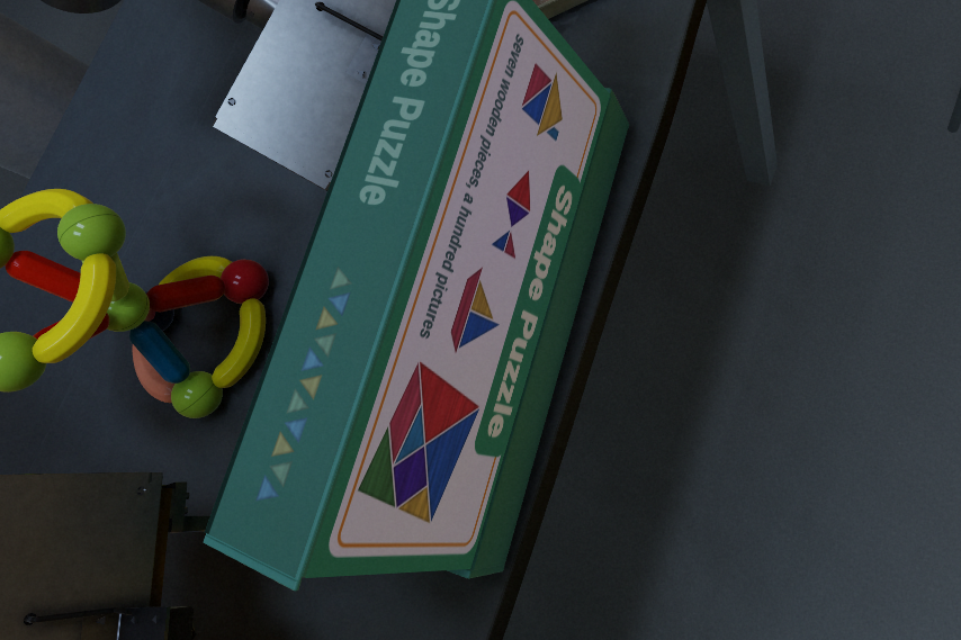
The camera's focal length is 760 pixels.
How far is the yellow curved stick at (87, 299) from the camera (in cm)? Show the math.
Actual size: about 6.6 cm
Edges: (50, 363), (112, 259)
Size in pixels = sqrt((112 - 50)^2 + (363 - 259)^2) = 121 px
Distance from the camera = focal length * actual size / size in pixels = 760 * 6.6 / 121 = 41.5 cm
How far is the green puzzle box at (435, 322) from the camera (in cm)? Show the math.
Actual size: about 29.6 cm
Edges: (345, 575), (546, 17)
Size in pixels = sqrt((546 - 345)^2 + (575 - 17)^2) = 593 px
Distance from the camera = focal length * actual size / size in pixels = 760 * 29.6 / 593 = 37.9 cm
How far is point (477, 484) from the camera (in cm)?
42.2
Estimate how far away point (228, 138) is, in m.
0.66
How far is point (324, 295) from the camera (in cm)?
35.4
